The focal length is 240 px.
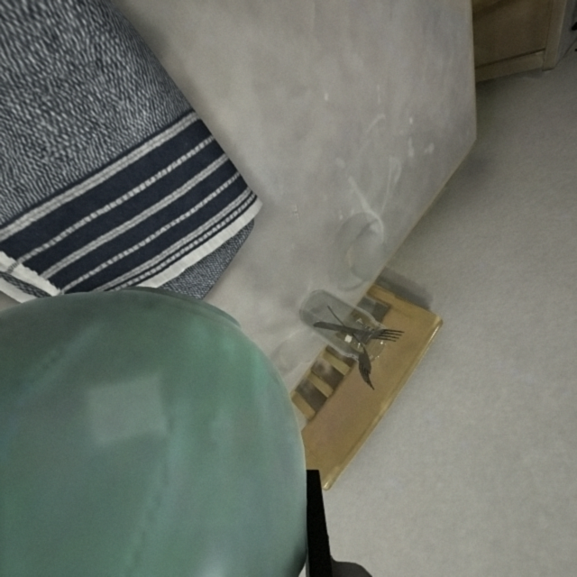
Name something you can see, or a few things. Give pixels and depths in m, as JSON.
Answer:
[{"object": "clear glass jar", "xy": [335, 324], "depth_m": 0.373}]

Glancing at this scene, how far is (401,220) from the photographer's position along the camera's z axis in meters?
0.53

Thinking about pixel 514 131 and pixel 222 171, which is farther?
pixel 514 131

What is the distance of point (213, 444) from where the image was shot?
55 millimetres

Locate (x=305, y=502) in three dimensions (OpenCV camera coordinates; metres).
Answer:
(0.005, 0.070, 0.080)

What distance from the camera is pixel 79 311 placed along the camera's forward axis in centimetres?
6.7

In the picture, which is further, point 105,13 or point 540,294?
point 540,294

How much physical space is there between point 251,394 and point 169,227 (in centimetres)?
21.4

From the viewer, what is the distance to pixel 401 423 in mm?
535

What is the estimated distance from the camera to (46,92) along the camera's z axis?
0.513 ft

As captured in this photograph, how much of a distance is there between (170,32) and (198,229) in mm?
171

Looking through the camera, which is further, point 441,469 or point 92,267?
point 441,469

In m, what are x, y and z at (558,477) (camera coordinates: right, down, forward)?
(0.430, 0.301, 0.389)

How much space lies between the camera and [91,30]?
158 millimetres

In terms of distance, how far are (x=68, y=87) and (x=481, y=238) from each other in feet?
2.76

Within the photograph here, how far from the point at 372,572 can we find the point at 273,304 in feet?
1.69

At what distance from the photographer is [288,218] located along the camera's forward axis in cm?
35.8

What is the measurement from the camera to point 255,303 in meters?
0.38
